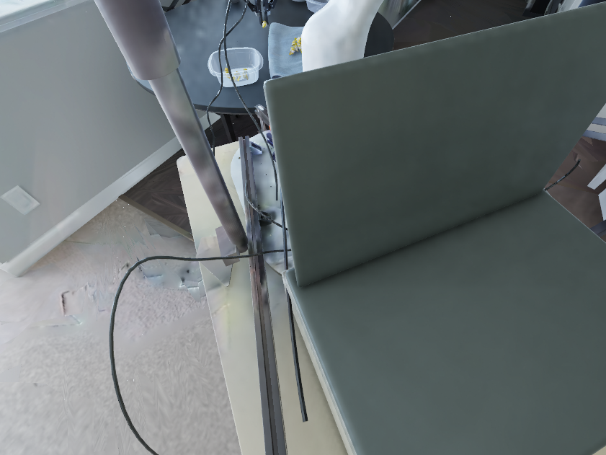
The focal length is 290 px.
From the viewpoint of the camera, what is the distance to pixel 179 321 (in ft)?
4.168

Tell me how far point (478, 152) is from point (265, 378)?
378 mm

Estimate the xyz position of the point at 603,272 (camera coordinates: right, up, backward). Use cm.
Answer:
(38.1, -5.7, -36.4)

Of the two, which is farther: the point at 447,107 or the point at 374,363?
the point at 374,363

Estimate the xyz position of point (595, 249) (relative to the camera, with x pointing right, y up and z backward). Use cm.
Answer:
(39.0, -2.9, -38.4)

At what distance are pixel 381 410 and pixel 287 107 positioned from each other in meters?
0.293

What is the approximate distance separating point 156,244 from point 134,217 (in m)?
0.245

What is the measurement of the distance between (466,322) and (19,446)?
4.979 feet

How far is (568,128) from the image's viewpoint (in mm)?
342

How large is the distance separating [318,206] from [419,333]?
7.58 inches

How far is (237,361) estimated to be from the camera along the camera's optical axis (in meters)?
0.440

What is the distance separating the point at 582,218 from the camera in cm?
152.1

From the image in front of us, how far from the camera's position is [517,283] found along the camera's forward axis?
1.181ft

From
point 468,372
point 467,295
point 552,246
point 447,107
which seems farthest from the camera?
point 552,246

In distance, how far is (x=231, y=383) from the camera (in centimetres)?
42.3

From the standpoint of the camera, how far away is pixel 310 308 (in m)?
0.351

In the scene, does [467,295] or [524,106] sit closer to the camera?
[524,106]

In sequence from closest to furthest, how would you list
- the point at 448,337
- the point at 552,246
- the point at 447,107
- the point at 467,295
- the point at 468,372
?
the point at 447,107 < the point at 468,372 < the point at 448,337 < the point at 467,295 < the point at 552,246

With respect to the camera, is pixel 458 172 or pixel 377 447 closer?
pixel 377 447

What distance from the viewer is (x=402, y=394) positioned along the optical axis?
0.298m

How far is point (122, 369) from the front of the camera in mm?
1169

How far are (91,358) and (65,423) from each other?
8.63 inches

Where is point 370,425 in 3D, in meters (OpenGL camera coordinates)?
(0.066, -0.192, -0.284)
